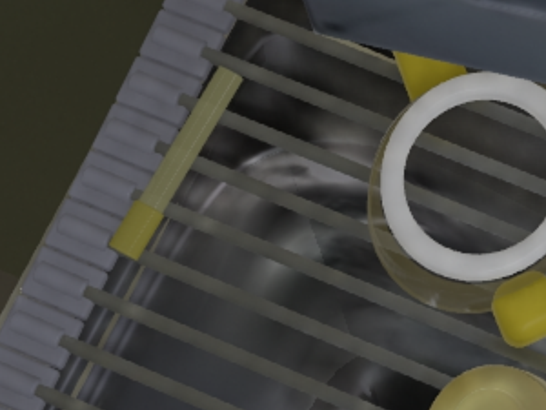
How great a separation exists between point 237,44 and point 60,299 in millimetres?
116

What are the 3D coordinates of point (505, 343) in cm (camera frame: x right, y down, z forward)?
(8.1, 4.9, 119.9)

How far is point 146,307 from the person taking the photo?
123.5 cm

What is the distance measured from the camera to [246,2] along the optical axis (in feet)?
4.153

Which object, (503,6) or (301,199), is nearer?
(503,6)

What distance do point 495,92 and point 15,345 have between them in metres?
0.196

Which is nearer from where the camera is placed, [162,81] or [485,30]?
[485,30]

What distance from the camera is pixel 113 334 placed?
1.232 m

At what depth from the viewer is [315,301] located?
1367 mm

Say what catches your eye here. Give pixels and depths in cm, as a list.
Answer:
- pale yellow tube [210, 108]: 123.8 cm
- white-rimmed container [532, 297]: 118.0 cm

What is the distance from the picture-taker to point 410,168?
1245 millimetres

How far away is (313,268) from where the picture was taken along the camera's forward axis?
48.00 inches

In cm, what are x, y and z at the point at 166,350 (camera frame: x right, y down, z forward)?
(-3.9, 5.4, 125.9)

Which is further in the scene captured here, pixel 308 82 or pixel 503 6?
pixel 308 82

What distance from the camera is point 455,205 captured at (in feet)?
4.002

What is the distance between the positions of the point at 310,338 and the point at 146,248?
16.8 cm

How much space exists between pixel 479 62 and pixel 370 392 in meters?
0.550

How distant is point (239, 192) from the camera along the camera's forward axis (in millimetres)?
1252
